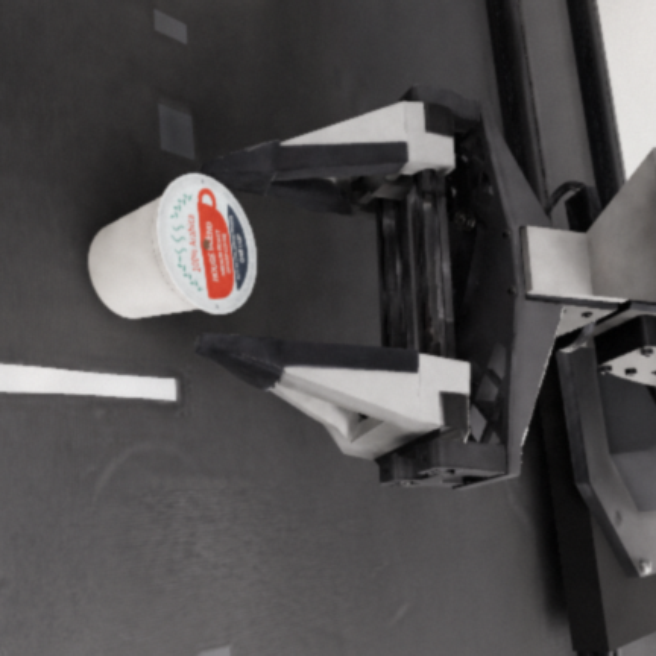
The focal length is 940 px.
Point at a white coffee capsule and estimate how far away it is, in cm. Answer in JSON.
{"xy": [141, 248], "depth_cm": 32.1}
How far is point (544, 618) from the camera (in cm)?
57.6
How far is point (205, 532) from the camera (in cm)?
36.6
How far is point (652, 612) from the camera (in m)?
0.609
